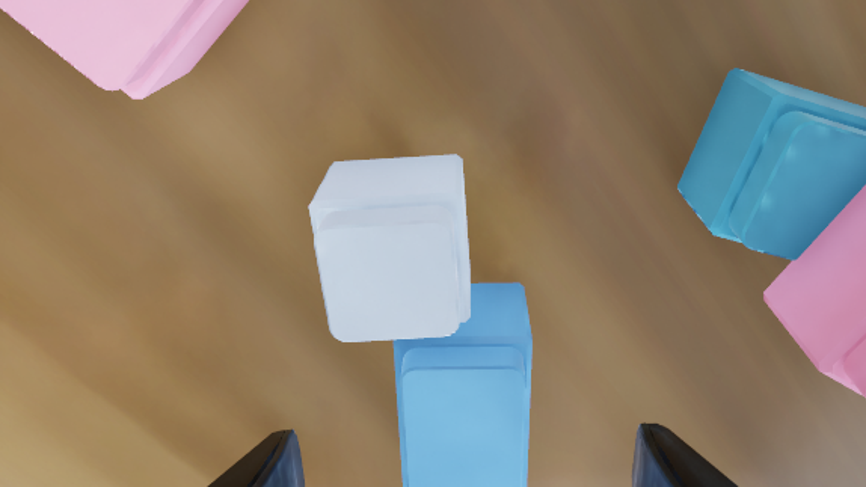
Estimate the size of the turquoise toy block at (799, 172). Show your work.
Real size: about 2.3 cm
Edge pixels: (700, 134), (855, 194)
Apparent size = sqrt((855 - 700)^2 + (194 - 134)^2) = 166 px
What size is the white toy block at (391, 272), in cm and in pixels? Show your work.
Real size: about 2.7 cm
Edge pixels: (384, 158), (396, 339)
Apparent size = sqrt((396 - 384)^2 + (339 - 158)^2) = 181 px
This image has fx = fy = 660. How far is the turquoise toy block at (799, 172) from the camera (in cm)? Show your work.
Depth = focal length * real size / apparent size = 660 * 2.3 / 166 = 9.1 cm
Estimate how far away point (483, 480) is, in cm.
9.9
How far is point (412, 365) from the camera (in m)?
0.09
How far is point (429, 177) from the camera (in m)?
0.09
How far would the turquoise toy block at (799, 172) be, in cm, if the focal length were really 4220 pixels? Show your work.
Depth = focal length * real size / apparent size = 4220 * 2.3 / 166 = 58.5 cm
